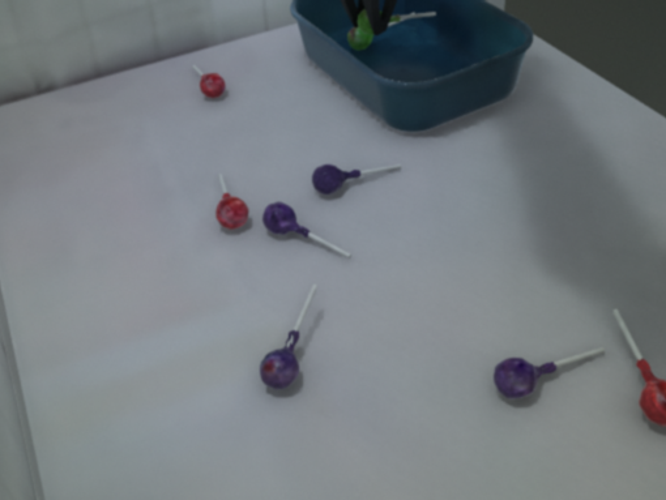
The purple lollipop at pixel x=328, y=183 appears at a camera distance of 64.3 centimeters.
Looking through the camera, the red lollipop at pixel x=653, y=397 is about 45.3 centimeters away.
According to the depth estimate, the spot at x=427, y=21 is 86.4 centimeters from the camera.
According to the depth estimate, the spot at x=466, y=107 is 71.6 centimeters from the camera.
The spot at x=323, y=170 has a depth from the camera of 64.4 centimeters.
